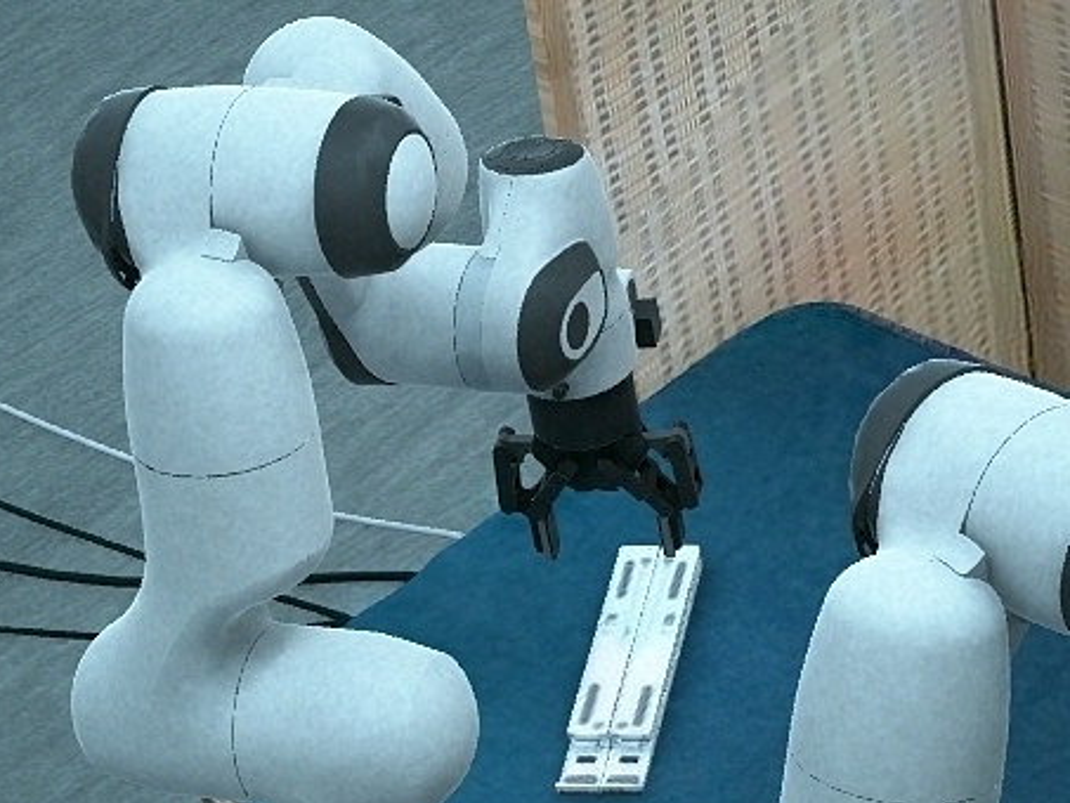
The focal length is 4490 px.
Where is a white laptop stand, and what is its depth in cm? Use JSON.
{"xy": [646, 624], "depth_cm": 326.2}
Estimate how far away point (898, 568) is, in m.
2.237
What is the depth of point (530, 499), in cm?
316.9
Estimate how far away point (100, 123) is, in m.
2.614
